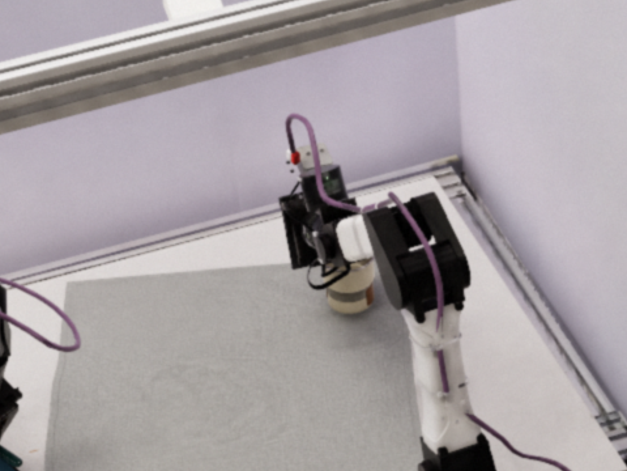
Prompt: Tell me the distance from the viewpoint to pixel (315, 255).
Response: 356 centimeters

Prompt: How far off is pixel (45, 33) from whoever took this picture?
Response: 365 centimeters

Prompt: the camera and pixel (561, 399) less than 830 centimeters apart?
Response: yes

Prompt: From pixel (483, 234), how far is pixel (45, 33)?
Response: 71 centimeters

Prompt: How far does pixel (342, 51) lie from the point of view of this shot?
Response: 383 centimeters

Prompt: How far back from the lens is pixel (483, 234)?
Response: 388 centimeters

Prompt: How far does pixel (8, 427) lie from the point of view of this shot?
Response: 358 centimeters

